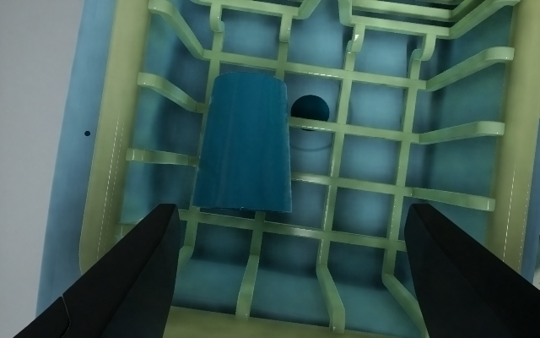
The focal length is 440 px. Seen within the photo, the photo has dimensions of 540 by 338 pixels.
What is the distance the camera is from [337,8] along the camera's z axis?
0.681 ft

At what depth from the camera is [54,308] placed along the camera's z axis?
71 millimetres

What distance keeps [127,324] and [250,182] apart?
3.54 inches

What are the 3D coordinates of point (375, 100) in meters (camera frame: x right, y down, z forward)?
(0.049, -0.032, 0.207)

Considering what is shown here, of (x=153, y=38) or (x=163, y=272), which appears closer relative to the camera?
(x=163, y=272)

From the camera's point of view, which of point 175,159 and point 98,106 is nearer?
point 98,106

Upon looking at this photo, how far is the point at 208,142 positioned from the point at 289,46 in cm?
6.9

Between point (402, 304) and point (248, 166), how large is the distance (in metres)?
0.079

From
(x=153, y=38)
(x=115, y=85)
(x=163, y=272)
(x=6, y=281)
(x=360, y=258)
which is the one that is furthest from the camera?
(x=6, y=281)

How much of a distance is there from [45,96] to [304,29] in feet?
0.492

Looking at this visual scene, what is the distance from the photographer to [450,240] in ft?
0.290

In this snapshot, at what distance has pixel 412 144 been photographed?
0.206 metres

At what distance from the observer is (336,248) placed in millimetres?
205

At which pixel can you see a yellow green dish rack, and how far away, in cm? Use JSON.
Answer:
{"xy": [509, 209], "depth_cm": 14.0}

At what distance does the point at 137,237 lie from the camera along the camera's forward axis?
0.294 ft

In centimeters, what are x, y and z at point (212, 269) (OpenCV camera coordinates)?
(-2.4, 4.2, 18.6)

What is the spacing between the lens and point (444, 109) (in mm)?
200

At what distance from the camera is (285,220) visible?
0.675 feet
